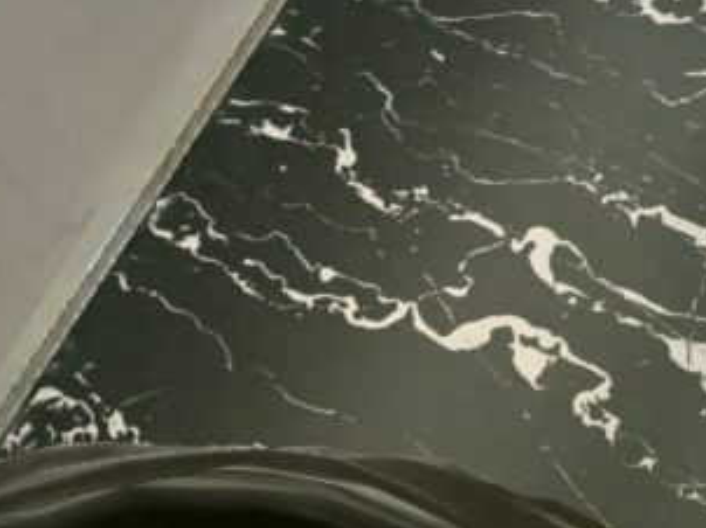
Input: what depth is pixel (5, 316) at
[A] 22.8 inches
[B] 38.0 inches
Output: [A] 22.8 inches
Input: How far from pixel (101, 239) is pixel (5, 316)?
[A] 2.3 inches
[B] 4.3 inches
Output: [A] 2.3 inches
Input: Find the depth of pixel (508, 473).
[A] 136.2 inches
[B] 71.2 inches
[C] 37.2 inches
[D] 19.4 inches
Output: [D] 19.4 inches
